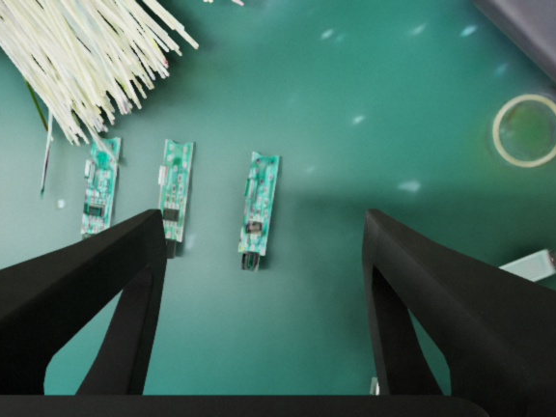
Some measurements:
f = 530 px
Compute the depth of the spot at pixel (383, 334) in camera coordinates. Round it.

11 cm

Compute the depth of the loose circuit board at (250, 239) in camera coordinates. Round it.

17 cm

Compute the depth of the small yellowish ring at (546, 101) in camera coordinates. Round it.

16 cm

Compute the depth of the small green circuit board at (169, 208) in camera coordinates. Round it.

17 cm

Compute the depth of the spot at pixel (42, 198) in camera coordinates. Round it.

16 cm

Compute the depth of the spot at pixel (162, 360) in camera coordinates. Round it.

17 cm

